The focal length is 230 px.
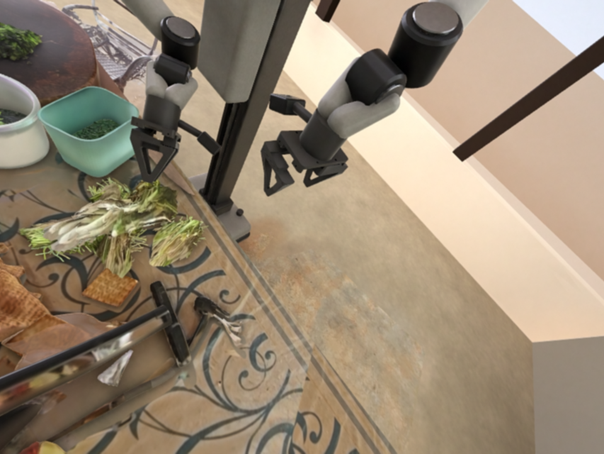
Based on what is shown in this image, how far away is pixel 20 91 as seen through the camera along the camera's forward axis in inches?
16.27

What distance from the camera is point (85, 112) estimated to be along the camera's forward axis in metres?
0.478

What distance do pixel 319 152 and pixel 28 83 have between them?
0.680 meters

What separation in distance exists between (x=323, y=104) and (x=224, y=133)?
758 mm

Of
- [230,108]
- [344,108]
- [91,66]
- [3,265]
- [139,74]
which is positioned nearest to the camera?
[344,108]

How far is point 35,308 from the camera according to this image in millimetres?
342

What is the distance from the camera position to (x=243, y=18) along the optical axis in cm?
51.3

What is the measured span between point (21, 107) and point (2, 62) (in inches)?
5.84

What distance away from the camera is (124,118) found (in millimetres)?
522

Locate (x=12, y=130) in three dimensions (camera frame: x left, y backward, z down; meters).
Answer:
(0.499, -0.370, -0.166)

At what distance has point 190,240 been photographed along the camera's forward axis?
0.494 metres

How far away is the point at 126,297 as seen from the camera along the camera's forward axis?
41.3 centimetres

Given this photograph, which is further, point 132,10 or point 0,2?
point 0,2

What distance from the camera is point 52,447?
0.931 ft

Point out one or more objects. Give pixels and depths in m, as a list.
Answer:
- mint green plastic container (86, 103): 0.471 m
- long black bar (21, 384): 0.262 m
- woven chair (127, 73): 1.371 m
- square cracker (117, 288): 0.411 m

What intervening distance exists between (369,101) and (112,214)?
0.466 m

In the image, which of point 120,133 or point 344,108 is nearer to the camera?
point 344,108

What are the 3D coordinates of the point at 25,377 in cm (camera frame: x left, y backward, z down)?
(34.2, -26.7, 18.3)
